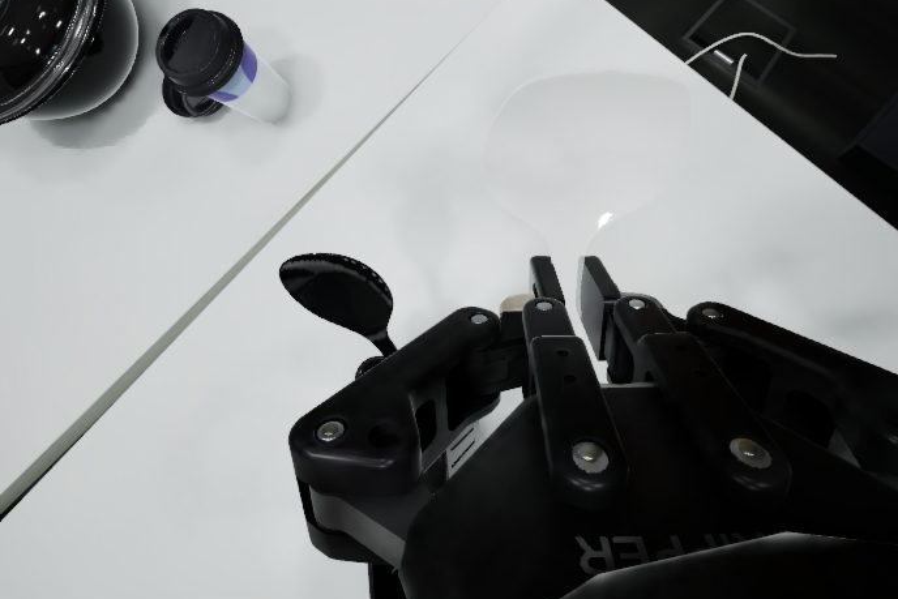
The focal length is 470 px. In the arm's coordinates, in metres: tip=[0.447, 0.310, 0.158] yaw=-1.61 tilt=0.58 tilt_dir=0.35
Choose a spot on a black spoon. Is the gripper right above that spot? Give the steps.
Black spoon: at (315, 283)
Going straight down, the gripper lands at: (584, 303)
Gap right in the image ≈ -0.151 m
Gap up in the image ≈ 0.010 m
Image right, in the arm's axes = (cos(yaw), sin(yaw)) = (cos(-1.61), sin(-1.61)) = (-0.039, -0.999)
Image up, in the arm's axes = (-sin(yaw), cos(yaw)) = (0.999, -0.039)
Move = gap right · image right + gap up · image up = -0.151 · (-0.039, -0.999) + 0.010 · (0.999, -0.039) = (0.016, 0.150) m
Target = tip + move = (0.447, 0.310) + (0.016, 0.150) = (0.463, 0.460) m
Length of the move = √(0.016² + 0.150²) = 0.151 m
Lined up (within 0.02 m)? 0.151 ≥ 0.02, so no
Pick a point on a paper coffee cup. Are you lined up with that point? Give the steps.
Paper coffee cup: at (249, 80)
Going straight down, the gripper lands at: (584, 303)
Gap right in the image ≈ -0.303 m
Gap up in the image ≈ 0.220 m
Image right, in the arm's axes = (cos(yaw), sin(yaw)) = (cos(-1.61), sin(-1.61)) = (-0.039, -0.999)
Image up, in the arm's axes = (-sin(yaw), cos(yaw)) = (0.999, -0.039)
Move = gap right · image right + gap up · image up = -0.303 · (-0.039, -0.999) + 0.220 · (0.999, -0.039) = (0.232, 0.294) m
Target = tip + move = (0.447, 0.310) + (0.232, 0.294) = (0.679, 0.604) m
Length of the move = √(0.232² + 0.294²) = 0.375 m
Lined up (within 0.02 m)? 0.375 ≥ 0.02, so no
